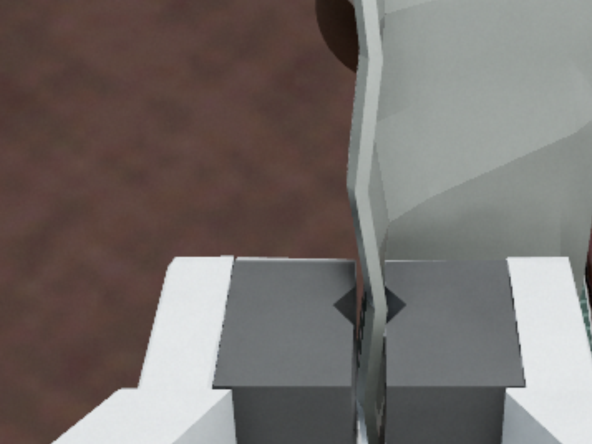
Q1. Estimate depth: the surface at (309, 355). Roughly is fine. Tell me briefly.
A1. Its depth is about 0.08 m.

Q2. How far do you reckon the surface at (533, 231) is from the surface at (498, 330)? Roughly is fine. Tell me briefly.
A2. 0.03 m or so.

Q3. distance camera the surface at (428, 342)
Roughly is fine. Tell me briefly.
A3. Its depth is about 0.08 m.

Q4. Which of the surface at (533, 231) or the surface at (569, 304) is the shorter distance from the camera? Tell me briefly.
A4. That's the surface at (569, 304).

Q5. how far is the surface at (428, 342) from the surface at (569, 304) in real life
Roughly is fine. Tell me briefly.
A5. I'd say 0.01 m.

Q6. Estimate the camera's range to the surface at (516, 30). Roughly is fine. Tell me briefly.
A6. It's roughly 0.10 m from the lens.

